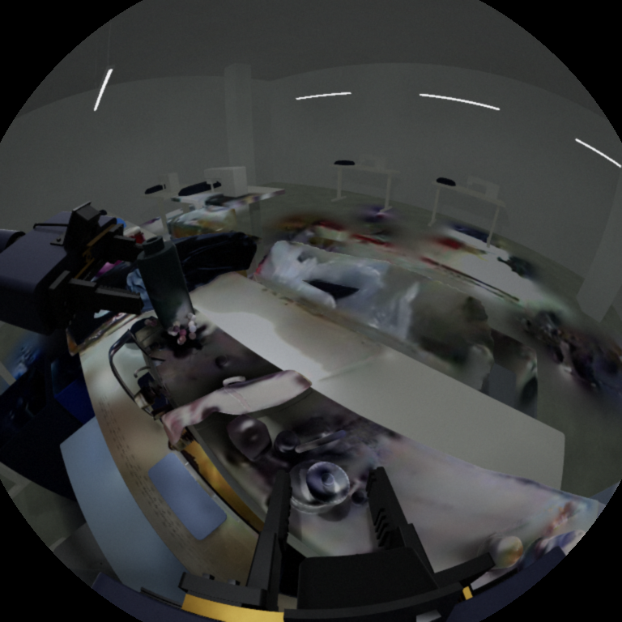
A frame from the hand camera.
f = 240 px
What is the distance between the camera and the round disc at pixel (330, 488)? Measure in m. 0.100
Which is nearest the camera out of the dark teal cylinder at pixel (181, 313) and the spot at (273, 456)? spot at (273, 456)
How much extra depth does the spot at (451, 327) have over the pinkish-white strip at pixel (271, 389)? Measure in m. 0.476
